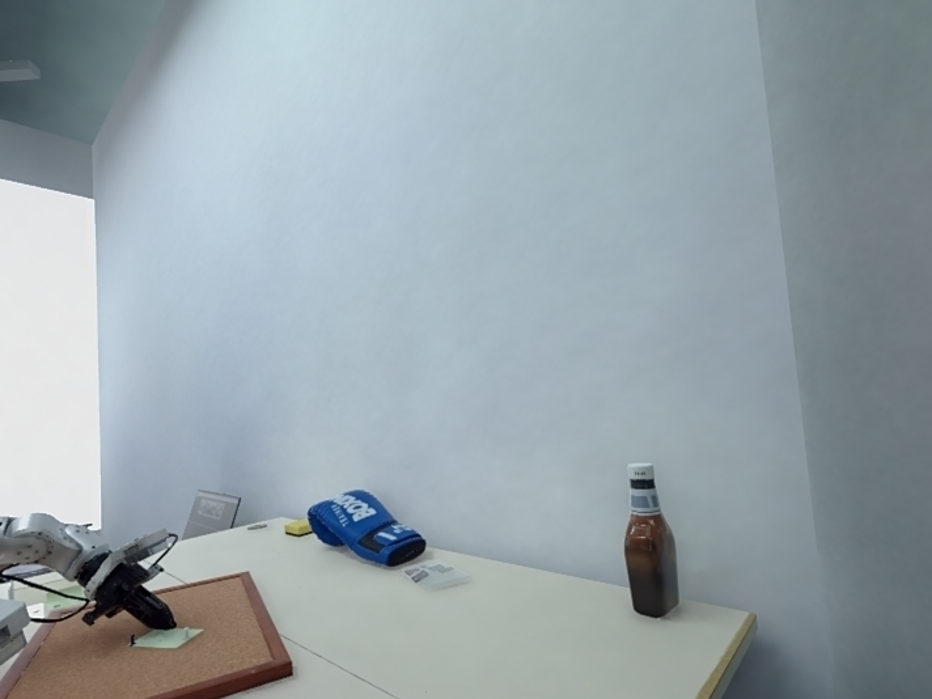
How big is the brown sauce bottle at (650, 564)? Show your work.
True size ~ 17.2 cm
Opposite edges: (644, 480), (655, 618)
Size in pixels = sqrt((655 - 644)**2 + (618 - 480)**2) = 138 px
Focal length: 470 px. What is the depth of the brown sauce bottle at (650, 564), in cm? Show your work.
Depth = focal length * true size / size in pixels = 470 * 17.2 / 138 = 58.6 cm
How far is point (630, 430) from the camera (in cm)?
72.5
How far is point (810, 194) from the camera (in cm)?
54.5
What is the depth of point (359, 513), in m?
1.010
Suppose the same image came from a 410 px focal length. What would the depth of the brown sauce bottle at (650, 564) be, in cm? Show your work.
Depth = focal length * true size / size in pixels = 410 * 17.2 / 138 = 51.1 cm
